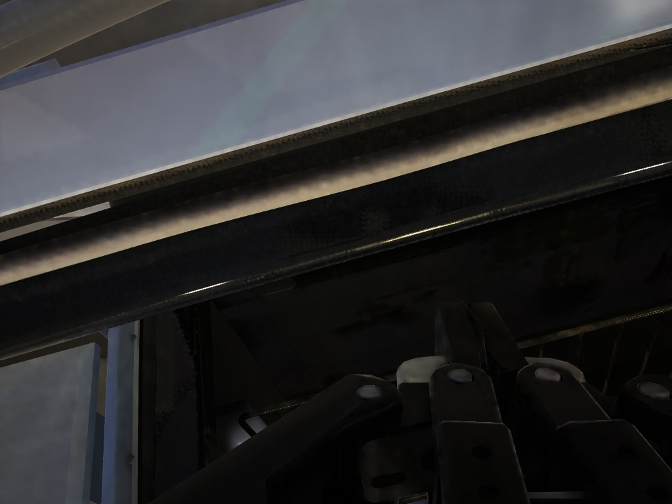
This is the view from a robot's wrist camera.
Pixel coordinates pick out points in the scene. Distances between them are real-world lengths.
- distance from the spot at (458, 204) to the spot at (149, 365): 474 mm
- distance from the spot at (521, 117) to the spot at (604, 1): 60 mm
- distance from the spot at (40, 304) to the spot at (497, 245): 567 mm
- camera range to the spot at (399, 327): 841 mm
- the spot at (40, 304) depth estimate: 251 mm
